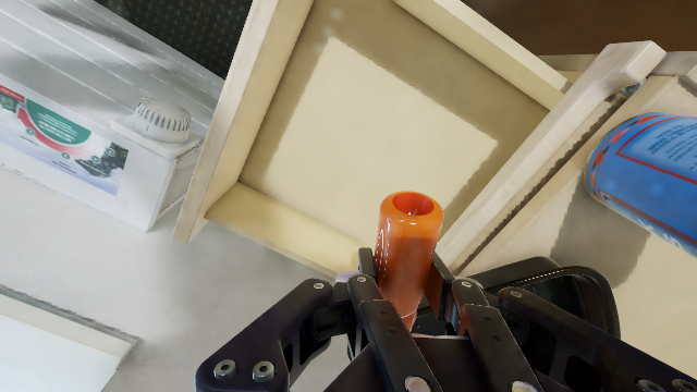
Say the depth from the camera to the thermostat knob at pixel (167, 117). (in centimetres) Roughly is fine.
36

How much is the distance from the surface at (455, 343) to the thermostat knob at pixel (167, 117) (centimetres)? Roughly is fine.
40

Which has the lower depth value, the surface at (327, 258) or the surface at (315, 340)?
surface at (315, 340)

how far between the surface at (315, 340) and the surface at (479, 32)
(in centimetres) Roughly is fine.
28

